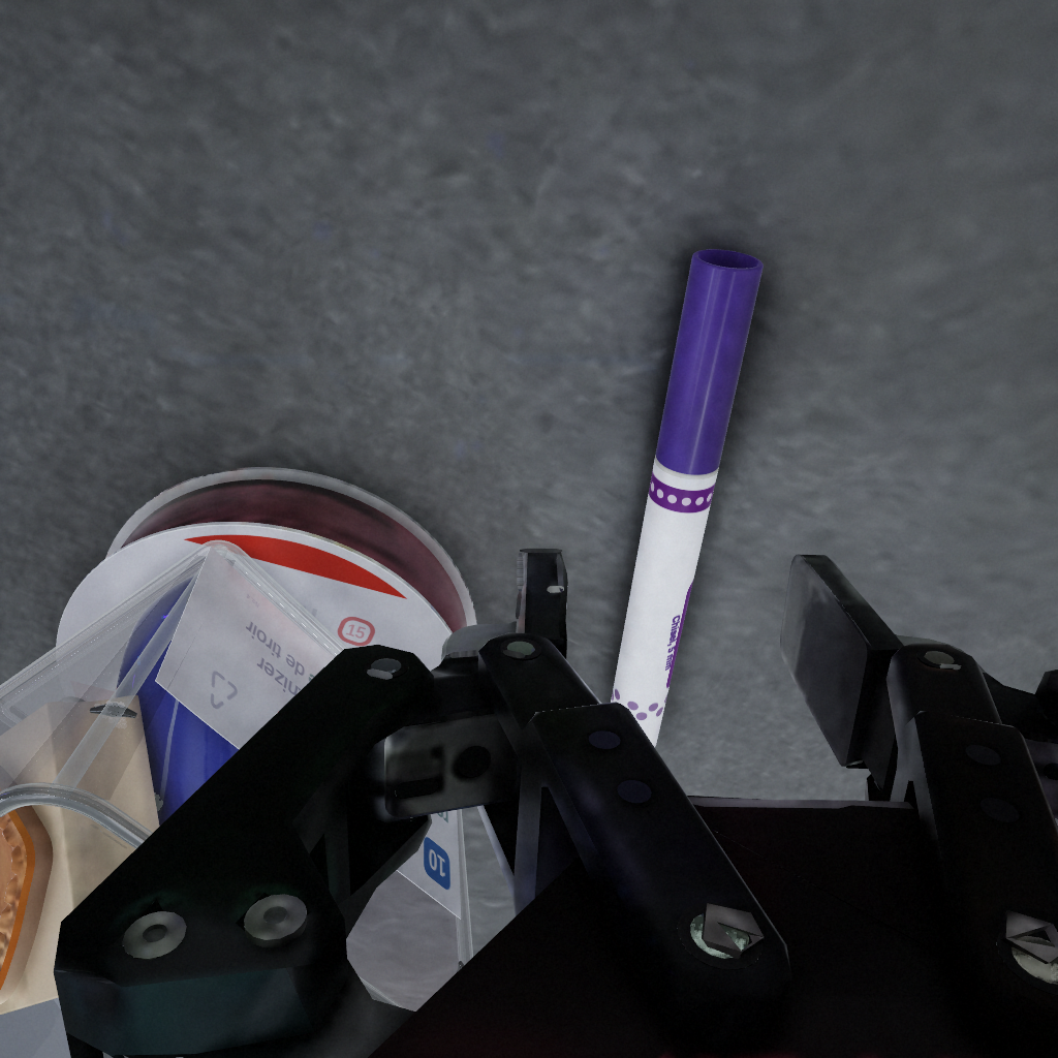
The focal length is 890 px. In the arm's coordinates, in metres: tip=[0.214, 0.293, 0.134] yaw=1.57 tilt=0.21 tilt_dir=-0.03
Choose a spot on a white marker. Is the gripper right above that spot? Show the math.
White marker: at (673, 529)
Spot straight below the gripper: (652, 508)
Error right in the image ≈ 0.005 m
Error up in the image ≈ -0.004 m
Image right, in the arm's axes = (cos(yaw), sin(yaw)) = (cos(1.57), sin(1.57)) = (0.001, 1.000)
Image up, in the arm's axes = (-sin(yaw), cos(yaw)) = (-1.000, 0.001)
Move = error right × image right + error up × image up = 0.005 × (0.001, 1.000) + (-0.004) × (-1.000, 0.001) = (0.004, 0.005) m
New position = tip + move = (0.214, 0.293) + (0.004, 0.005) = (0.218, 0.298) m
Distance to move = √(0.004² + 0.005²) = 0.006 m
Lined up (within 0.02 m)? 0.006 < 0.02, so yes
